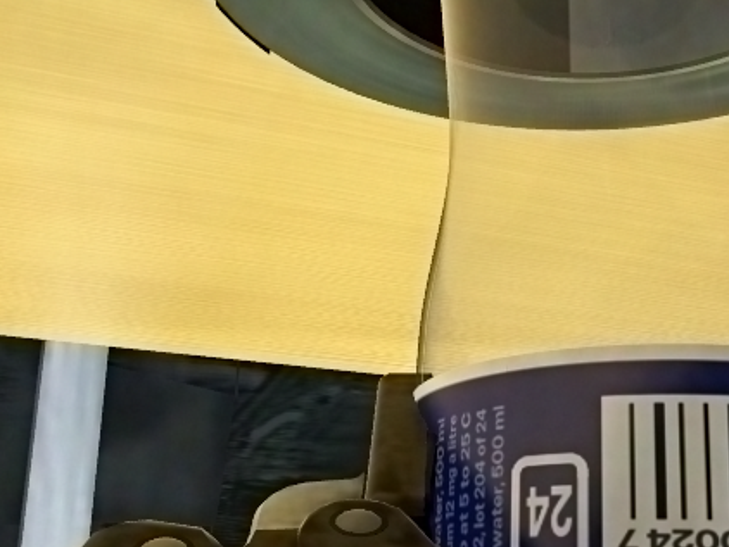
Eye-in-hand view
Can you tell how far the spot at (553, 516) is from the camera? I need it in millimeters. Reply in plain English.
The spot at (553, 516) is at a depth of 127 millimeters.

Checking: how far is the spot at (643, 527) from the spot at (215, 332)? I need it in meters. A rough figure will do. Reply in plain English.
The segment joining the spot at (643, 527) and the spot at (215, 332) has a length of 0.47 meters.

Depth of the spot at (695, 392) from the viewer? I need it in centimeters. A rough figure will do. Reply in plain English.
From the viewpoint of this photo, the spot at (695, 392) is 13 centimeters away.

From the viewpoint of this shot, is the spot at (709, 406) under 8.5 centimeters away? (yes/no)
No.

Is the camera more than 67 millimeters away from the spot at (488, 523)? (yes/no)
Yes.

